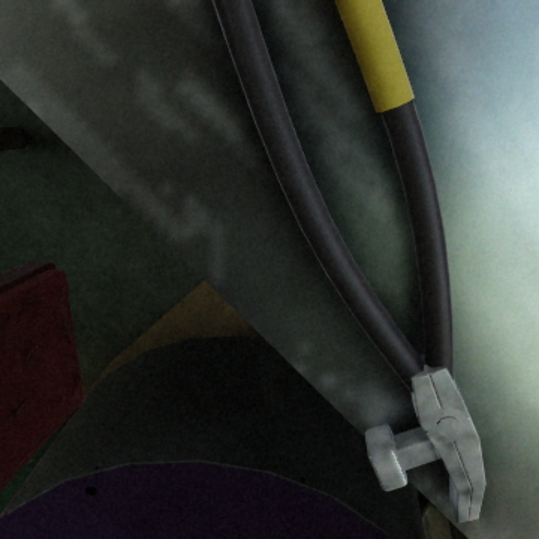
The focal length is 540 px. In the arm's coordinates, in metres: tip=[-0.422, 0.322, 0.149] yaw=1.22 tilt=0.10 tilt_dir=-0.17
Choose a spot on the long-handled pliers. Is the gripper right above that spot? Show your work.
Long-handled pliers: pixel (402, 452)
Where the gripper would land: (336, 187)
Gap right in the image ~ 0.023 m
Gap up in the image ~ -0.093 m
Image right, in the arm's axes = (cos(yaw), sin(yaw)) = (cos(1.22), sin(1.22)) = (0.344, 0.939)
Image up, in the arm's axes = (-sin(yaw), cos(yaw)) = (-0.939, 0.344)
Move = gap right * image right + gap up * image up = 0.023 * (0.344, 0.939) + (-0.093) * (-0.939, 0.344) = (0.095, -0.010) m
New position = tip + move = (-0.422, 0.322) + (0.095, -0.010) = (-0.327, 0.312) m
Length of the move = sqrt(0.095**2 + (-0.010)**2) = 0.096 m
Lined up (within 0.02 m)? 0.096 >= 0.02, so no
